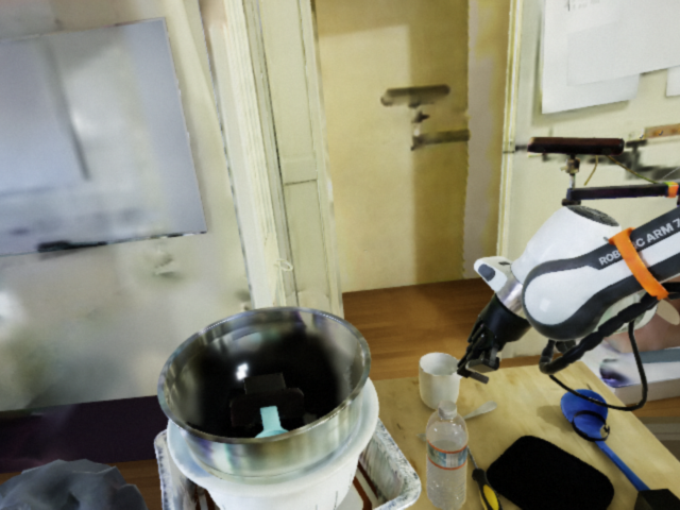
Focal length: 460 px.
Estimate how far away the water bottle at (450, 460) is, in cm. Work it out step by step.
True span ≈ 6.4 cm
Edge pixels: (426, 460), (467, 460)
Span in pixels = 467 - 426 = 41 px
Depth = focal length · true span / span in pixels = 460 · 6.4 / 41 = 71.8 cm
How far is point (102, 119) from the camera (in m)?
2.01
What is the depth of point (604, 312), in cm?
52.7
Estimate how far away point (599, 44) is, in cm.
188.5
